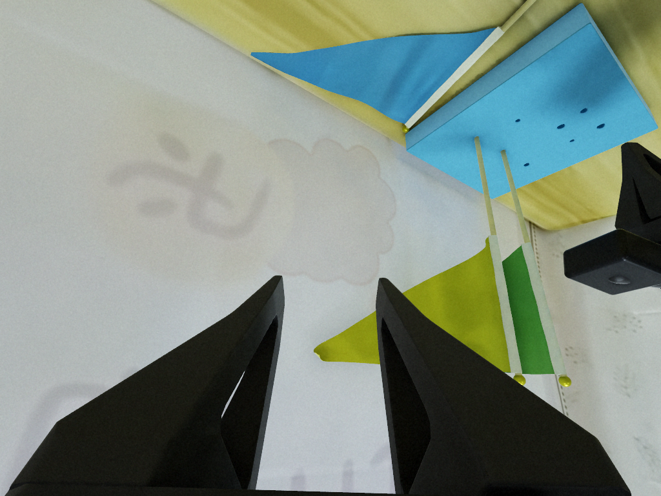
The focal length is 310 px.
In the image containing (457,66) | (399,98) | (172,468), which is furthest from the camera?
(399,98)

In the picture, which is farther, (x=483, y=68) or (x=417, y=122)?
(x=417, y=122)

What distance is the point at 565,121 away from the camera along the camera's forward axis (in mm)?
348

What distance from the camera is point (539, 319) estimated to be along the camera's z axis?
30.6 cm

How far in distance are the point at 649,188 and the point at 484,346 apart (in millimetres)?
175

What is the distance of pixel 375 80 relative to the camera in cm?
33.7

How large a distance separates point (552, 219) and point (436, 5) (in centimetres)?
51.6

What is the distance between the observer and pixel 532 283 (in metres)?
0.320

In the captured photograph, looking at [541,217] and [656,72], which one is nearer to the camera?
[656,72]

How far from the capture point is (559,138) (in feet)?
1.223

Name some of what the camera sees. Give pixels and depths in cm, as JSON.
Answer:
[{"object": "green flag", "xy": [532, 316], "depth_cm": 30.9}, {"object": "blue flag", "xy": [409, 66], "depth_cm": 32.1}, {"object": "blue block", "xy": [566, 73], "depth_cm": 29.4}]

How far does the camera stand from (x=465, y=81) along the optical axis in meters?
0.337

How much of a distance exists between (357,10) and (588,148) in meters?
0.330

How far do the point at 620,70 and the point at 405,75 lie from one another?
0.196m

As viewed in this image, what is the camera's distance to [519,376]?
267 millimetres

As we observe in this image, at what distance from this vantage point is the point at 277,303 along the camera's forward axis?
106 millimetres

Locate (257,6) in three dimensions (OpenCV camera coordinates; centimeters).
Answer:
(-6.4, -21.4, 27.5)

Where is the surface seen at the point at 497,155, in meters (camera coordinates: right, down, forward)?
(0.218, -0.120, 0.405)
